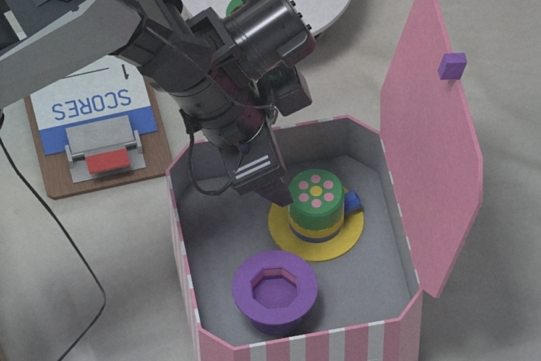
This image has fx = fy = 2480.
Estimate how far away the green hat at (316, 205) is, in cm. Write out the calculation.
Physical size ≈ 5.6 cm
Edges: (316, 169), (316, 230)
Size in the image = 230 - 169 = 61 px
Depth = focal length × physical size / size in the image = 2480 × 5.6 / 61 = 227.7 cm
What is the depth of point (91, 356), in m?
2.292
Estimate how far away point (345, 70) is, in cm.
246.3
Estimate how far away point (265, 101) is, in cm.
207.7
